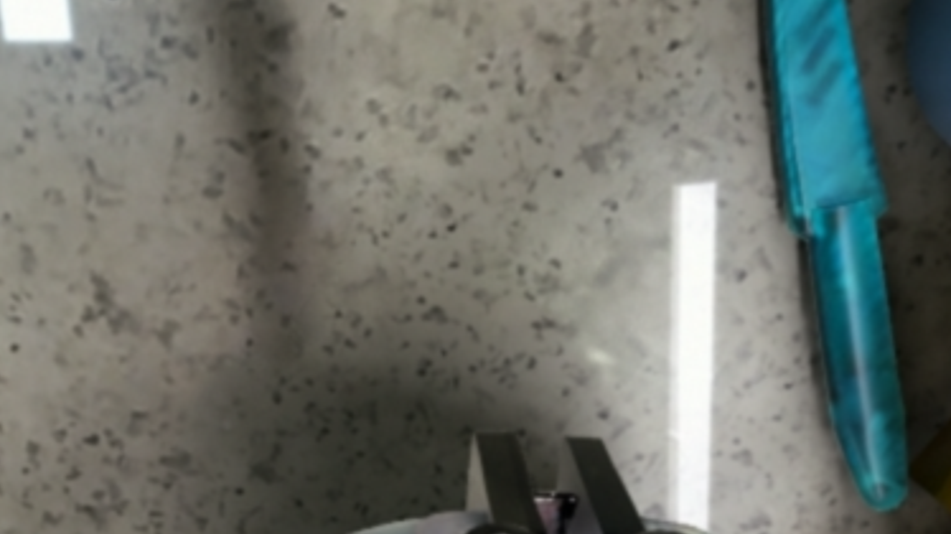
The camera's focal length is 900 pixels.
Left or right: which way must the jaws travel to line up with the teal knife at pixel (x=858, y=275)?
right
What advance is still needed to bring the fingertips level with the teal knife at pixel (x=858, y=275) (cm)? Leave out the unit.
9.0
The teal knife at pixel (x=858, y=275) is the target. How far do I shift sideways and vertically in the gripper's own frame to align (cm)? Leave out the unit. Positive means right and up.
10.2, 1.6
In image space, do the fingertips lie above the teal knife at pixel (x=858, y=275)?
no
